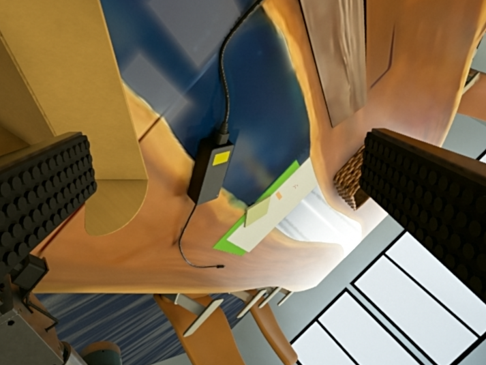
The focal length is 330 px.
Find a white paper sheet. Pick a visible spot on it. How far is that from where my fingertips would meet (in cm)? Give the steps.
Where the fingertips would meet: pixel (228, 149), depth ≈ 13.1 cm
White paper sheet: pixel (277, 204), depth ≈ 91.0 cm
Ahead = object depth - fingertip depth = 91.0 - 13.1 = 77.9 cm
Right of the fingertips ≈ 11.5 cm
Down from the fingertips ≈ 3.0 cm
Distance = √(ahead² + right² + down²) = √(77.9² + 11.5² + 3.0²) = 78.8 cm
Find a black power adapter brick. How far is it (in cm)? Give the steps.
Pixel: (207, 179)
Opposite edges: (195, 159), (227, 167)
Size in pixels = √((227 - 195)² + (167 - 159)²) = 33 px
Physical size ≈ 5.6 cm
Distance from the camera = focal length × physical size / size in pixels = 330 × 5.6 / 33 = 56.0 cm
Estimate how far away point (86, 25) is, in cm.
12.8
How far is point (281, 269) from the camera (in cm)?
151.7
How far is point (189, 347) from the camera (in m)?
1.567
